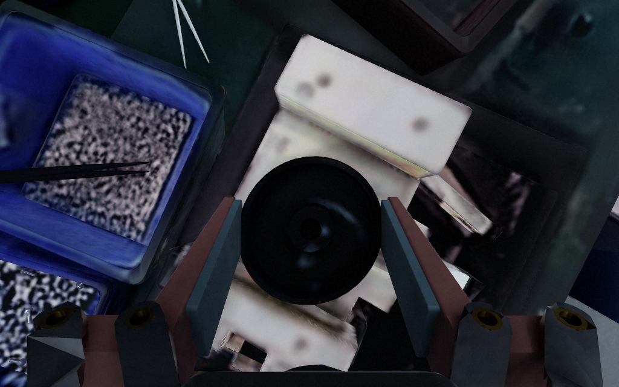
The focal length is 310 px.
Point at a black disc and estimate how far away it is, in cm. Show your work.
Pixel: (332, 240)
Opposite edges: (311, 156), (311, 304)
Size in pixels = 304 − 156 = 148 px
True size ≈ 6.1 cm
Distance = focal length × true size ÷ size in pixels = 310 × 6.1 ÷ 148 = 12.8 cm
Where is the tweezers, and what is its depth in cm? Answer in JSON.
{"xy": [45, 173], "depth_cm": 20.7}
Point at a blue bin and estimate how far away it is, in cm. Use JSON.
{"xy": [47, 65], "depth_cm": 22.1}
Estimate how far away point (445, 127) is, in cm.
14.8
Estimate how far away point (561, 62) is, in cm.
25.7
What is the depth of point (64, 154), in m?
0.236
